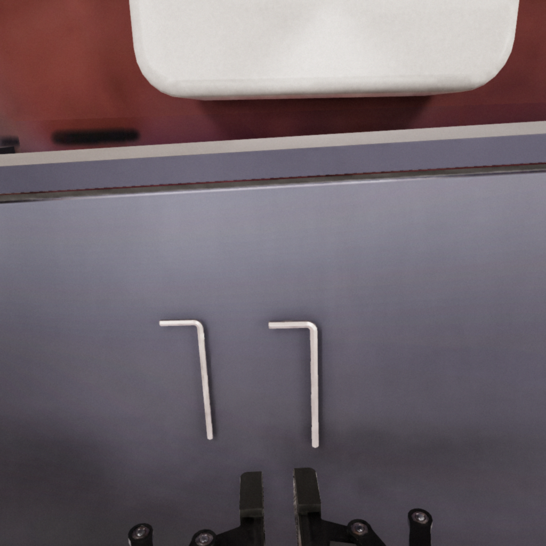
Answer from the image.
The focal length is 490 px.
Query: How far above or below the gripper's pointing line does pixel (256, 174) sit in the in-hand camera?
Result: Move 11.0 cm up.
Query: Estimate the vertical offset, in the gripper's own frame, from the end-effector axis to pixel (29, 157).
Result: 11.3 cm up relative to the gripper axis.
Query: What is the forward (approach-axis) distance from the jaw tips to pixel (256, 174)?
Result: Something like 3.4 cm.
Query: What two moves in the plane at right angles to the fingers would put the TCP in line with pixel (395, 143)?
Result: Shift it 4.3 cm to the right and 12.0 cm up.
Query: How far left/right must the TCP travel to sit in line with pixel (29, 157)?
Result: It comes to 11.0 cm to the left.
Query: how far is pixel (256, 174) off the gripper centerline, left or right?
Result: Maybe 0.6 cm to the left.
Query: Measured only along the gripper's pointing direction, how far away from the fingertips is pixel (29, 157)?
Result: About 8.8 cm along the axis.
